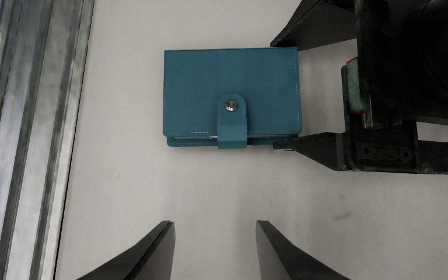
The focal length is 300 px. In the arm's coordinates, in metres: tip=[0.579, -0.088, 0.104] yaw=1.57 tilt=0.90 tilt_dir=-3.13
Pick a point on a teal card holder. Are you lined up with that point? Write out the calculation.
Teal card holder: pixel (242, 89)
Going straight down, the gripper lands at: (219, 206)
Gap right in the image ≈ 0.020 m
Gap up in the image ≈ 0.090 m
Image right, in the arm's axes = (cos(yaw), sin(yaw)) = (cos(1.57), sin(1.57)) = (0.001, 1.000)
Image up, in the arm's axes = (-sin(yaw), cos(yaw)) = (-1.000, 0.001)
Move = gap right * image right + gap up * image up = 0.020 * (0.001, 1.000) + 0.090 * (-1.000, 0.001) = (-0.090, 0.020) m
New position = tip + move = (0.579, -0.088) + (-0.090, 0.020) = (0.489, -0.068) m
Distance to move = sqrt((-0.090)^2 + 0.020^2) = 0.092 m
Lined up (within 0.02 m)? 0.092 >= 0.02, so no
